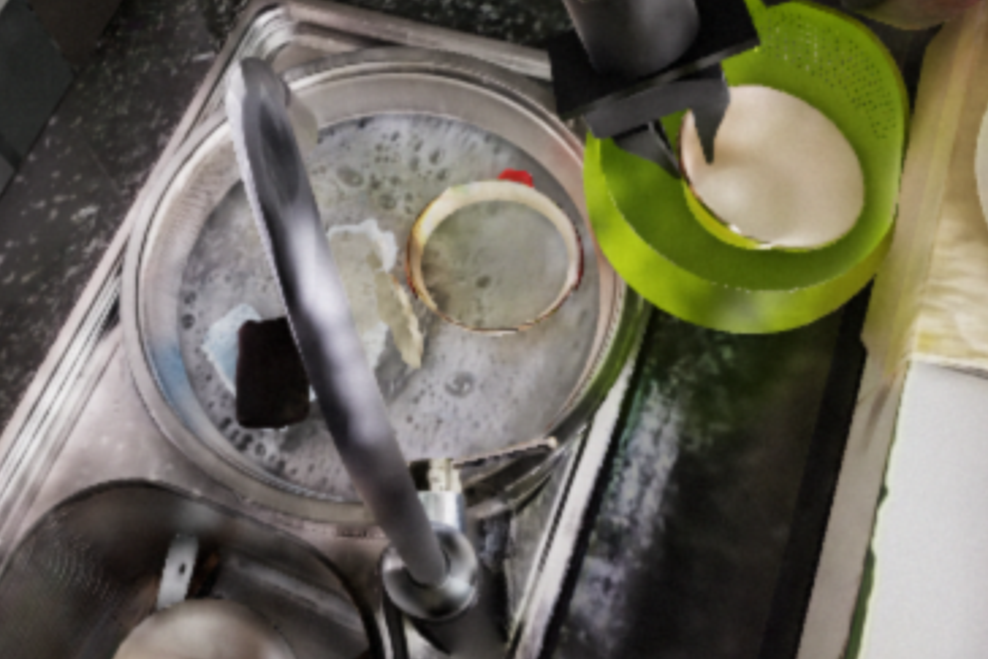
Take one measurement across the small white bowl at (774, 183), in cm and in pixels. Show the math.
Physical size ≈ 10.8 cm
Edge pixels: (681, 168), (863, 168)
Size in the image = 863 - 681 = 182 px
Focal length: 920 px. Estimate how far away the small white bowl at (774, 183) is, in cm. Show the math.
Distance = focal length * physical size / size in the image = 920 * 10.8 / 182 = 54.6 cm
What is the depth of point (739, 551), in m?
0.520
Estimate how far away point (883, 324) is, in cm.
45.5
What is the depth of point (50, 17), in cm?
186.0
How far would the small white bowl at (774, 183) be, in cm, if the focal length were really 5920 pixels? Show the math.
Distance = focal length * physical size / size in the image = 5920 * 10.8 / 182 = 351.3 cm
